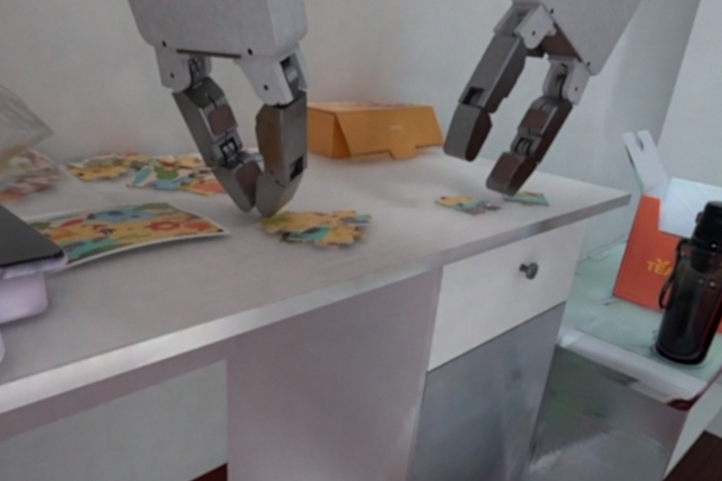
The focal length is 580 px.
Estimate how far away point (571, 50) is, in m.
0.628
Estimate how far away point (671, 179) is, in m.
1.134
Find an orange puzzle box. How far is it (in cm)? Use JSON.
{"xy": [381, 135], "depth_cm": 87.3}
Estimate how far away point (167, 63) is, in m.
0.502
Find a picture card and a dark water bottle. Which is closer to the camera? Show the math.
Picture card: pixel (126, 221), depth ≈ 51.8 cm
Dark water bottle: pixel (692, 323), depth ≈ 86.4 cm
Depths: 51.8 < 86.4
Closer: picture card
